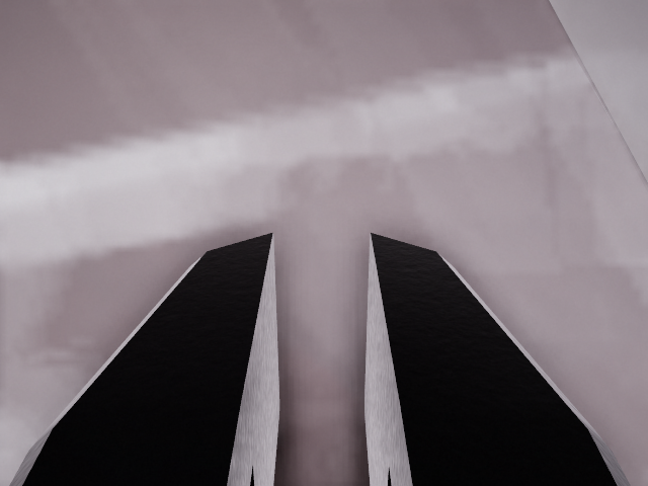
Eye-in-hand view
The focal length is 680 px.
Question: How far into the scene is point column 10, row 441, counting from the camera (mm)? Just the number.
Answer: 87

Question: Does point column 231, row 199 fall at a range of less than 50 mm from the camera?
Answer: No

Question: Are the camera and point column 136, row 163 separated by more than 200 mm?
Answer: No

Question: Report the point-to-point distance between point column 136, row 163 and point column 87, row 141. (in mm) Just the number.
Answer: 9

